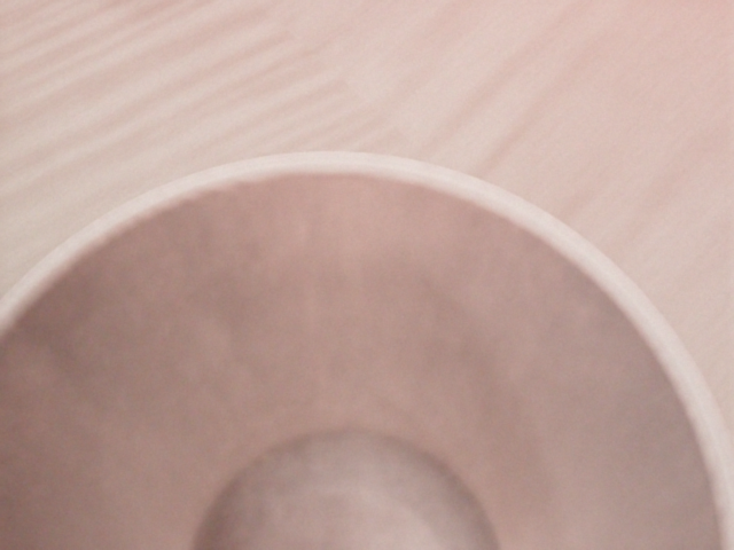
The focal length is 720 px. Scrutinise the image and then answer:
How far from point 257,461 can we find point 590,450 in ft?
0.262

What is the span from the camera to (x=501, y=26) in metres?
0.254

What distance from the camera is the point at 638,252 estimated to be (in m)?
0.213

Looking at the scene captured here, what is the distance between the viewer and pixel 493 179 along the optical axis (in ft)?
0.740

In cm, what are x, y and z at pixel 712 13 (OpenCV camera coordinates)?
(12.2, -9.3, 25.5)

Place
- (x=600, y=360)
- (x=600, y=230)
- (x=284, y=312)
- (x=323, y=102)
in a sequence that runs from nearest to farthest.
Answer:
(x=600, y=360), (x=284, y=312), (x=600, y=230), (x=323, y=102)

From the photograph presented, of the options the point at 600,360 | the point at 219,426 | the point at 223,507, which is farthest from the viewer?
the point at 223,507

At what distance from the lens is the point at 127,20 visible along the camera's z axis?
26.0 cm

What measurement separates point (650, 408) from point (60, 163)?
0.210 m

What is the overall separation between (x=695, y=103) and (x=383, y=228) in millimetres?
190

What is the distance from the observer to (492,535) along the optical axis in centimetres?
14.2

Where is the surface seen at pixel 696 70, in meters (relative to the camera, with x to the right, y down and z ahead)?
(0.111, -0.069, 0.243)

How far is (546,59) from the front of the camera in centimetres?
24.7

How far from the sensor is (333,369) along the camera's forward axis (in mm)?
125

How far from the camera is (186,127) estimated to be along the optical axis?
238mm

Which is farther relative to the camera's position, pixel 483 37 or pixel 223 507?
pixel 483 37

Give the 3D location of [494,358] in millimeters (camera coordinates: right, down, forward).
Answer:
(18, 12, 101)

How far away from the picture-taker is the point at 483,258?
8.5cm

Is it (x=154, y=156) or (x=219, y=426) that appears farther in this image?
(x=154, y=156)

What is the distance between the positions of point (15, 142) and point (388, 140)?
0.402ft

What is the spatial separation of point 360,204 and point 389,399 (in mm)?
59

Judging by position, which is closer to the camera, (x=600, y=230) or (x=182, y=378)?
(x=182, y=378)

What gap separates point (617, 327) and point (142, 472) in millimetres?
74
